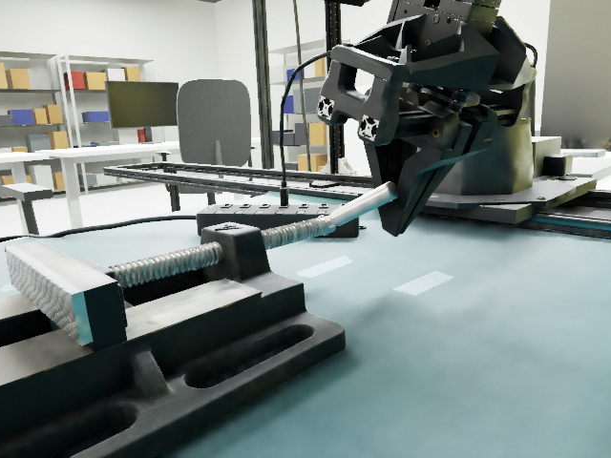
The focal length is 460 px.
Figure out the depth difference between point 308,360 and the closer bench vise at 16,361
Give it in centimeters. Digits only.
4.4
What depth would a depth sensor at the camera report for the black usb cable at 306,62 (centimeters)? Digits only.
38.8
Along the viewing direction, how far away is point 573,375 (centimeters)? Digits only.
20.2
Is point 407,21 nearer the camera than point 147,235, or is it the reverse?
point 407,21
